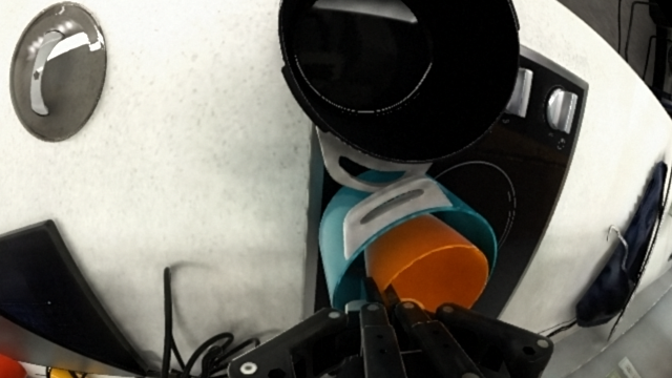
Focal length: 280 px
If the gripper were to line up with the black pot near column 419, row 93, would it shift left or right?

right

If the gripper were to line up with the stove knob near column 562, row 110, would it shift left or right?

right

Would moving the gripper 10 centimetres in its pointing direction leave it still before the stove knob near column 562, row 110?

no

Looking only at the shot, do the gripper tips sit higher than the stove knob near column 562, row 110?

no

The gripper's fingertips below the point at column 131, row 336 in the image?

no

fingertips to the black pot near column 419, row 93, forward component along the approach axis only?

3 centimetres

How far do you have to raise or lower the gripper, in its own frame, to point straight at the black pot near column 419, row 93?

13 centimetres up

